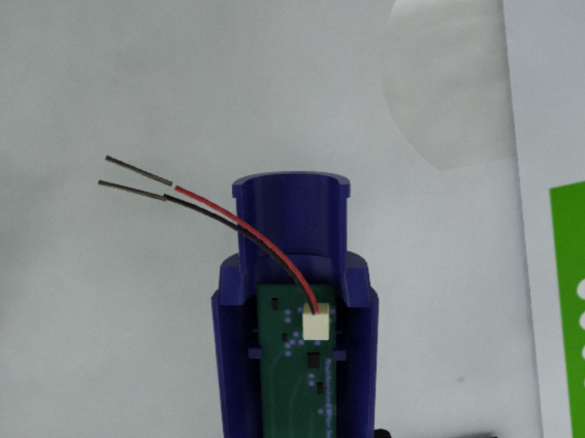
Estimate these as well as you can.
1. From where the camera is, is the blue shell seen at column 278, row 389 the more distant one compared to the point at column 112, row 288?
No
2. Can you estimate how far the blue shell seen at column 278, row 389 is from the point at column 33, row 195 in m?
0.117m
3. Find the real distance, not the image one, between the point at column 112, row 288 and the point at column 176, row 158. [m]
0.055m
4. Estimate how far from the lens the point at column 117, row 24 is. [m]
0.202m
5. How far does the point at column 91, row 2 lie from the point of view of this shot in m?
0.200m
6. From the camera, how far is the point at column 448, row 112 in m?
0.214m
